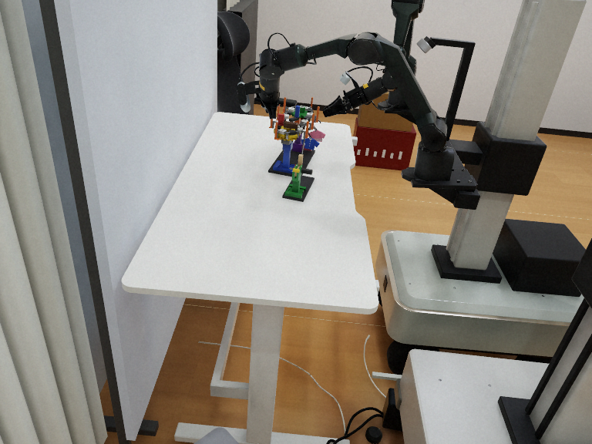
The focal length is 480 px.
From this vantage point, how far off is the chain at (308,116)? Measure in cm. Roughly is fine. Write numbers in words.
One hundred sixty-five centimetres.
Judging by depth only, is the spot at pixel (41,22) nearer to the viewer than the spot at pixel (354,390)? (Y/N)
Y.
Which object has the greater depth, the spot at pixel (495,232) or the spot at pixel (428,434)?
The spot at pixel (495,232).
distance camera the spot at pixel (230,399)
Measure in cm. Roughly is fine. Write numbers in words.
One hundred seventy centimetres.
